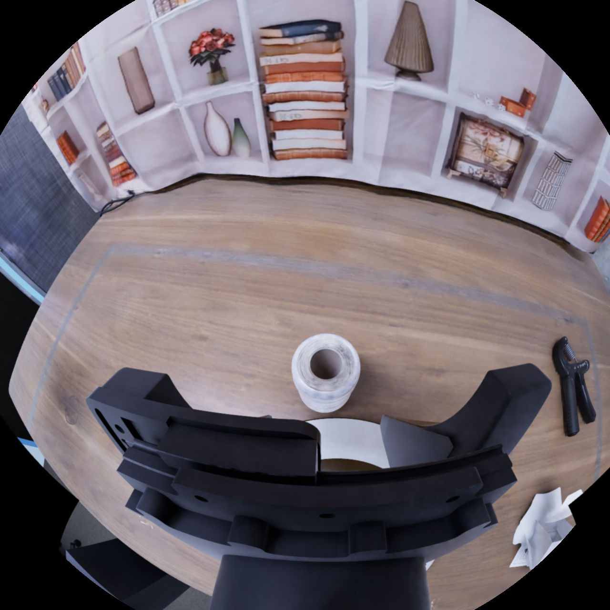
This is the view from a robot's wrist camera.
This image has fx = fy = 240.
Input: What's the remaining forward stroke to the white thread spool located at [323, 391] (millimeters)?
Output: approx. 11 mm
Input: Is the gripper's aim off the white thread spool located at [323, 391] by no more than 50 mm?
Output: yes
Input: What lateral and vertical jog brings the TCP onto the line toward the surface at [449, 154] (millimeters)?
Output: right 216 mm, then up 256 mm
Input: Before approaching the black grip strengthener located at [567, 374], how far must I move horizontally and vertically to be lined up (millimeters)?
Output: right 369 mm, then down 38 mm
Input: Along the approach direction, how far must the gripper still advance to reach the black grip strengthener located at [567, 374] (millimeters)?
Output: approx. 56 mm
Input: Can you tell me the distance from the gripper's fingers to the surface at [543, 366] (millimeters)?
Output: approx. 344 mm
Input: I need to point straight at the surface at [449, 416]. How much left/right, how much up/down (millimeters)?
Output: right 143 mm, then down 69 mm
Input: Determine the axial distance between the fingertips and the surface at [449, 154]. In millimeters, please.
Output: approx. 295 mm
